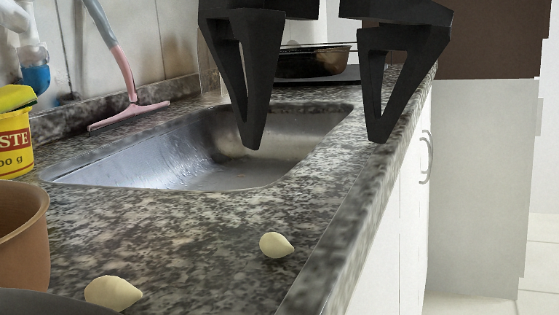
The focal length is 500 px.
(1) Tell me the distance between the tap seen at [36, 60] and the garlic clove seen at [275, 248]. In cm, please.
Solution: 58.5 cm
(2) Tell me the distance between the spot at pixel [345, 65] and the spot at pixel [372, 284]. In cm, please.
Solution: 93.7 cm
(3) Tell me the distance between the spot at pixel [407, 295] and the spot at pixel [426, 23]. In cm, please.
Solution: 84.8 cm
